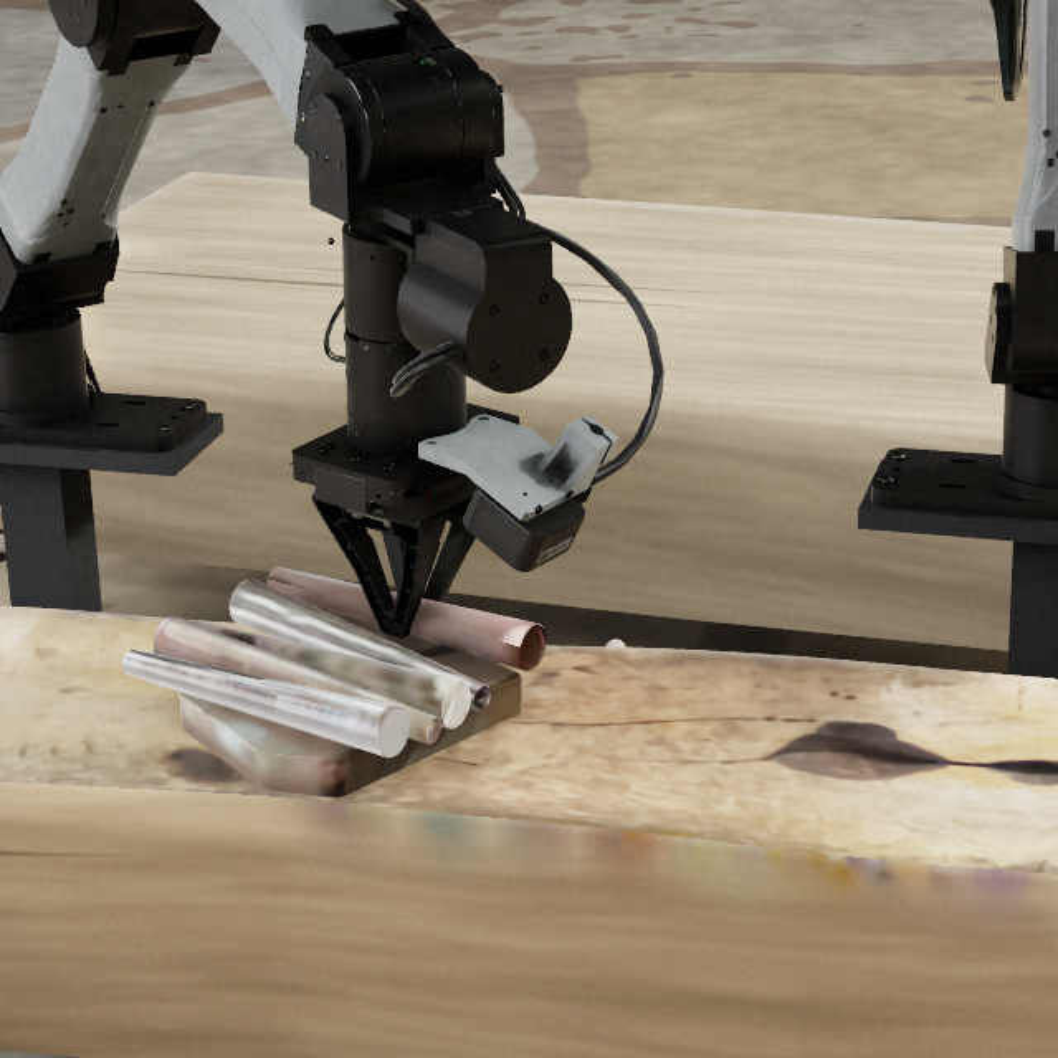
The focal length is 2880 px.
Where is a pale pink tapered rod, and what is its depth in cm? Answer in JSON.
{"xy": [506, 637], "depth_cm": 137.0}
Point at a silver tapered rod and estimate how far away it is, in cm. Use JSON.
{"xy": [349, 714], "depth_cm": 130.1}
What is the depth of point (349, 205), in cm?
129.4
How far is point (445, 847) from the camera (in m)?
1.300
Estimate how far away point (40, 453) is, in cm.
173.1
